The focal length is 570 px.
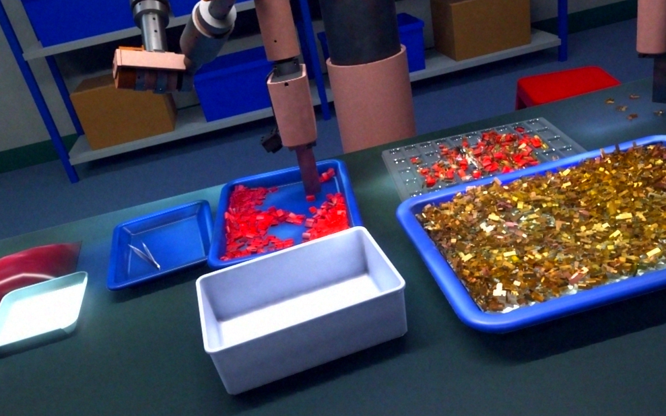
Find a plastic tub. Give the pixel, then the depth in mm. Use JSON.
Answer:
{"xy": [341, 276], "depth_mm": 641}

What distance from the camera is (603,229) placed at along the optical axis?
57.9 centimetres

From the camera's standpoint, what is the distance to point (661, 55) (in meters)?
0.79

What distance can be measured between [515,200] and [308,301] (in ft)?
0.83

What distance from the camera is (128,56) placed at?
891mm

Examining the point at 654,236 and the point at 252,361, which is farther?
the point at 654,236

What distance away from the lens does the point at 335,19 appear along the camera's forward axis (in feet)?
3.81

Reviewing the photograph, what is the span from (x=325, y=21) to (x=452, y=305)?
0.83 metres

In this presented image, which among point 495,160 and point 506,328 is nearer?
point 506,328

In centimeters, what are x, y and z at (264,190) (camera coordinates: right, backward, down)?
(-10.2, -86.0, -2.7)

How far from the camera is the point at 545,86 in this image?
190.0 centimetres

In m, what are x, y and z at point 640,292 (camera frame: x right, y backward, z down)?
(0.265, -0.494, 0.073)

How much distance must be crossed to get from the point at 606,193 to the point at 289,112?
0.37 meters

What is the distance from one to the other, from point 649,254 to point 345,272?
0.30 meters

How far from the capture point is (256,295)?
2.038 ft

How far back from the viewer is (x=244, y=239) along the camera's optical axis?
741 millimetres

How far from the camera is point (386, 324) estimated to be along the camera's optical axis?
0.53m

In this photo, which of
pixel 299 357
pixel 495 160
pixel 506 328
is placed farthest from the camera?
pixel 495 160

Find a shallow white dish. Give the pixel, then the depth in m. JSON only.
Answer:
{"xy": [48, 315], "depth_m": 0.696}
